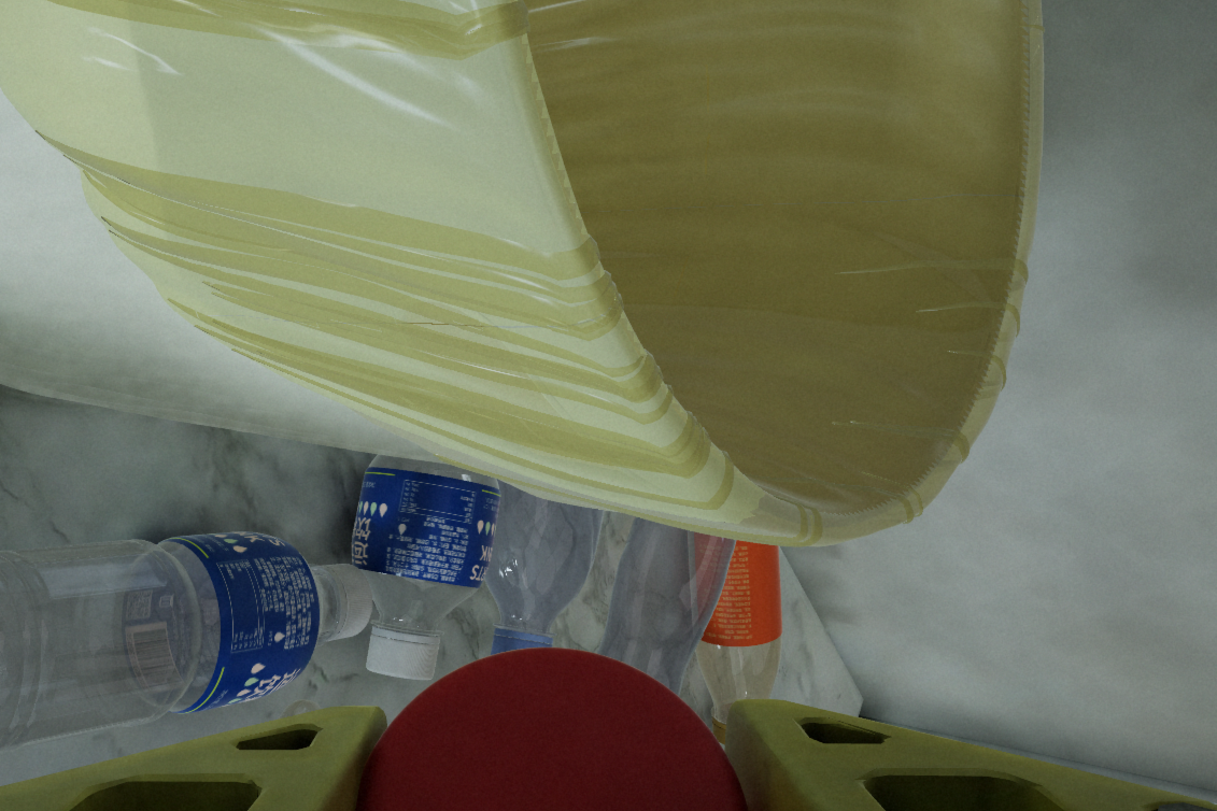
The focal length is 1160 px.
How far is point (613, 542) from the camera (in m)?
0.707
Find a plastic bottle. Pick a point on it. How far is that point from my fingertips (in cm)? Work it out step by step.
Where the fingertips would meet: pixel (541, 745), depth ≈ 9.8 cm
Plastic bottle: pixel (136, 609), depth ≈ 38.3 cm
Forward = object depth - fingertip depth = 38.3 - 9.8 = 28.5 cm
Right of the fingertips ≈ -13.0 cm
Down from the fingertips ≈ 6.1 cm
Straight-line distance = sqrt(forward^2 + right^2 + down^2) = sqrt(28.5^2 + (-13.0)^2 + 6.1^2) = 31.9 cm
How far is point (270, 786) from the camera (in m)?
0.074
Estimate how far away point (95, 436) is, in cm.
43.7
